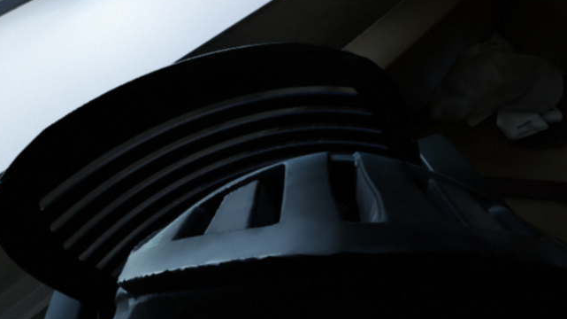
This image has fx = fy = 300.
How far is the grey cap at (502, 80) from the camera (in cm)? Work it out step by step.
Actual size ≈ 28.3 cm
Edges: (434, 88), (561, 75)
Apparent size = √((561 - 434)² + (88 - 75)²) = 128 px
Distance = focal length · actual size / apparent size = 300 · 28.3 / 128 = 66.3 cm
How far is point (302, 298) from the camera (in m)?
0.07
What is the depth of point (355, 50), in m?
0.55
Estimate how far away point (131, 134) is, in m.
0.33
